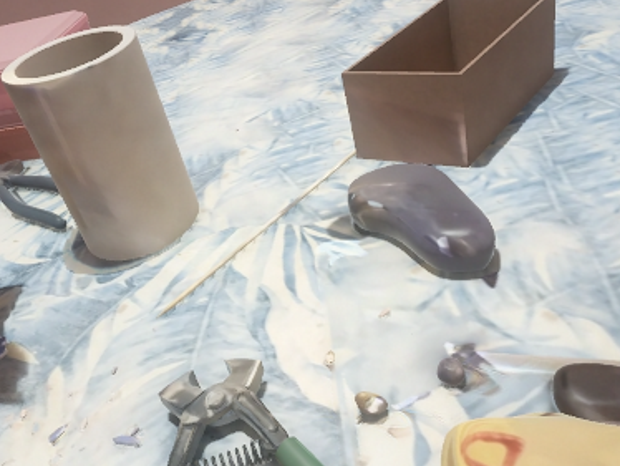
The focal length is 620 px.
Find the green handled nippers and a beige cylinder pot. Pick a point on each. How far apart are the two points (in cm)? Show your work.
Green handled nippers: pixel (237, 390), depth ≈ 34.2 cm
Beige cylinder pot: pixel (93, 95), depth ≈ 42.2 cm
Gap across the image ≈ 20.5 cm
Depth gap = 42.2 - 34.2 = 8.0 cm
Total distance = √(gap across the image² + depth gap²) = √(20.5² + 8.0²) = 22.0 cm
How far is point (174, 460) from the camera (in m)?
0.318
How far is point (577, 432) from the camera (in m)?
0.261
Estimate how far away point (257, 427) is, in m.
0.320
